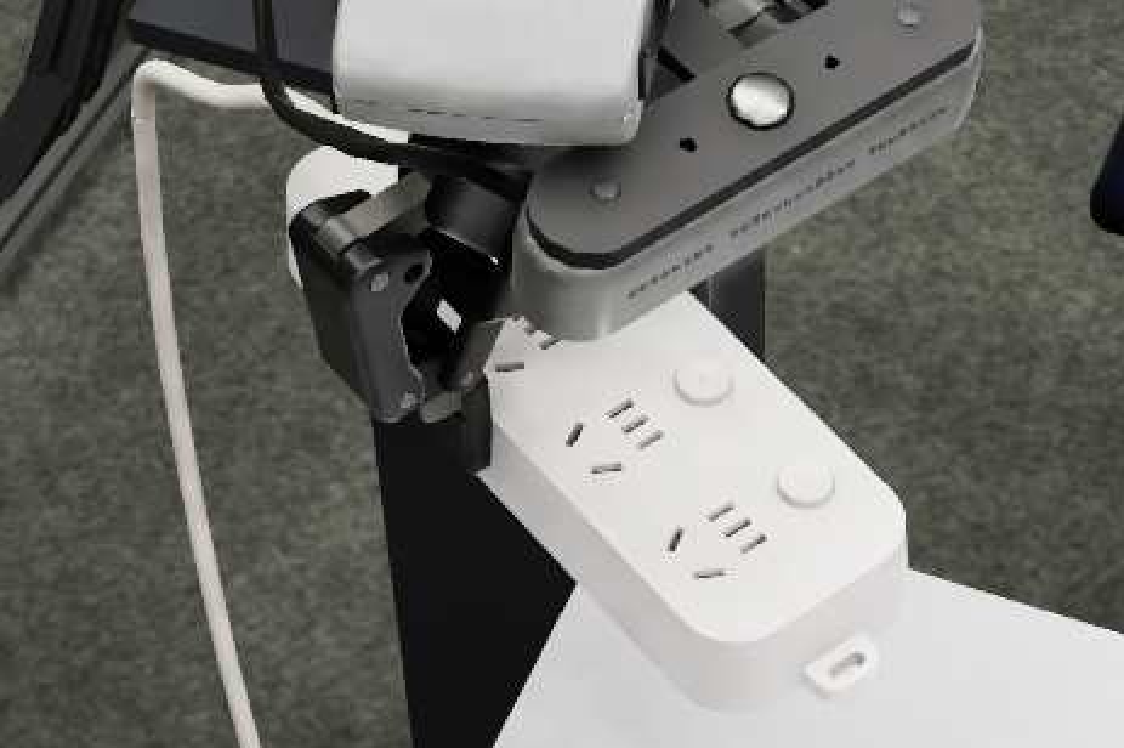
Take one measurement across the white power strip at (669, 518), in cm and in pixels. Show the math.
True span ≈ 7.4 cm
Edge pixels: (592, 597), (793, 395)
Span in the image = √((793 - 592)² + (597 - 395)²) = 285 px
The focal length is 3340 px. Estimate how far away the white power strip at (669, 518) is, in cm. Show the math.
Distance = focal length · true span / span in the image = 3340 · 7.4 / 285 = 86.7 cm
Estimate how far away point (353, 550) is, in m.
1.901
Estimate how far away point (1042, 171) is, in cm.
210.4
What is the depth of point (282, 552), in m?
1.899
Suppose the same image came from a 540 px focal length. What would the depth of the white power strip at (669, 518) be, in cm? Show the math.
Distance = focal length · true span / span in the image = 540 · 7.4 / 285 = 14.0 cm
